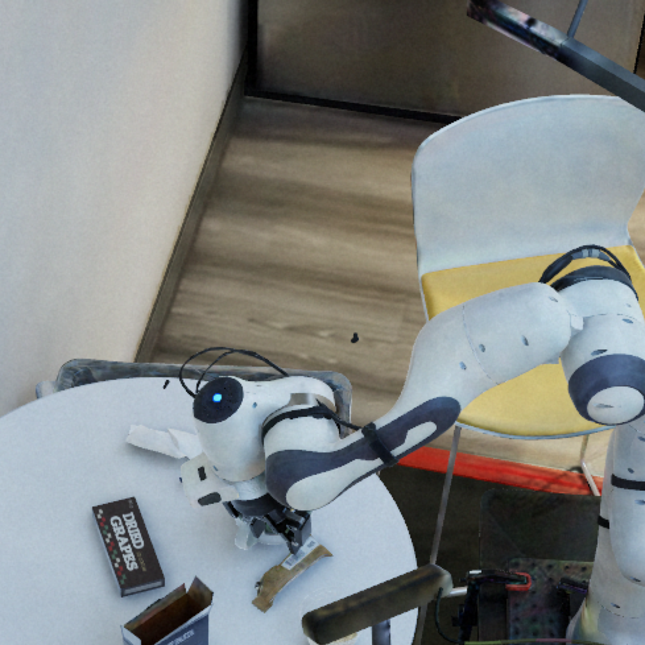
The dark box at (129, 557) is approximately 0.07 m in width.
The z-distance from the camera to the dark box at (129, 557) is 3.06 m.
